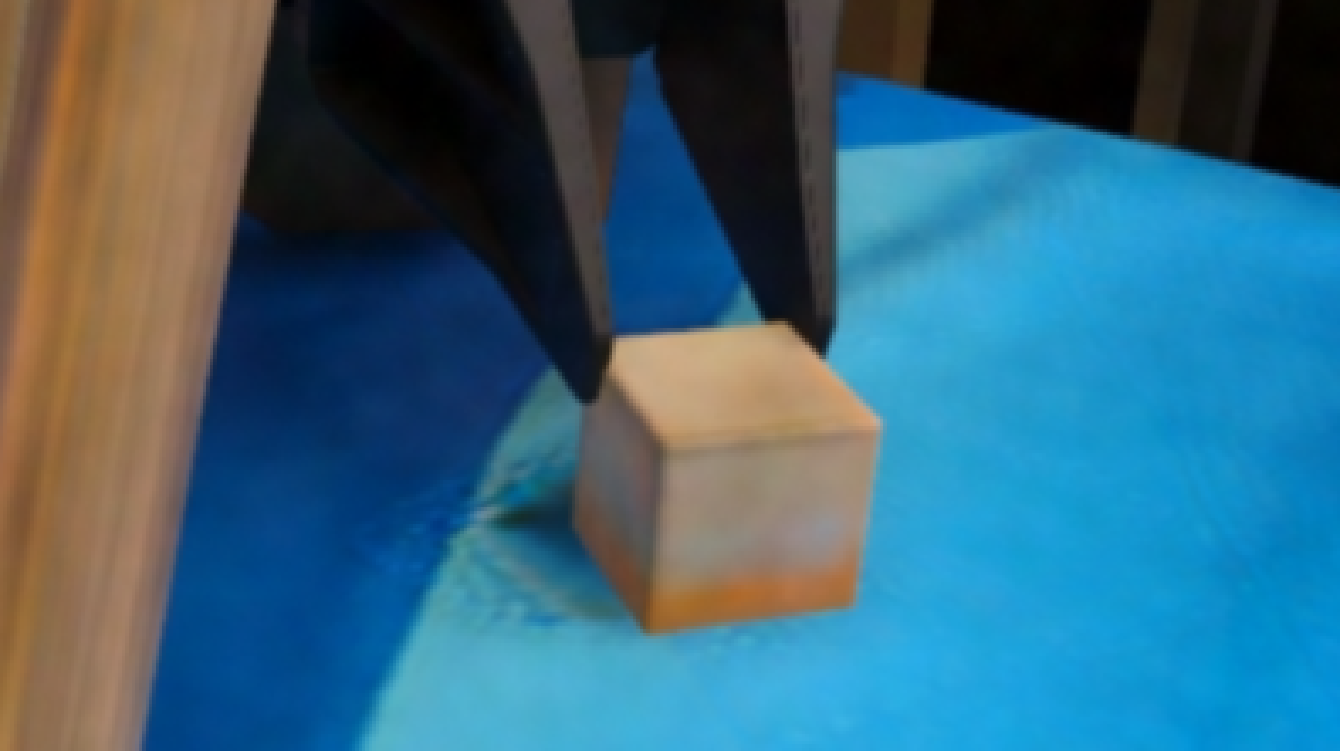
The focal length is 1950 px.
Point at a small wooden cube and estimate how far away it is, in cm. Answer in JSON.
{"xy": [678, 448], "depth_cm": 23.8}
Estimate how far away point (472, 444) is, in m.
0.298
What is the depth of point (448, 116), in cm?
29.3
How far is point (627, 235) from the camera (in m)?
0.389
